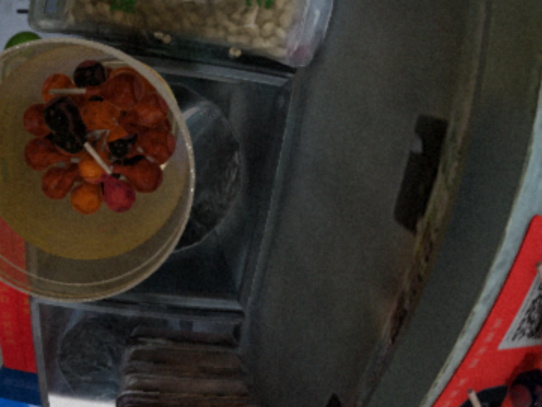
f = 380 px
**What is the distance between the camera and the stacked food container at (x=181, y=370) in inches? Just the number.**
15.4

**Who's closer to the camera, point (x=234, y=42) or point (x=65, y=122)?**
point (x=65, y=122)

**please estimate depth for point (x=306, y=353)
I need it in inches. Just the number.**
12.7

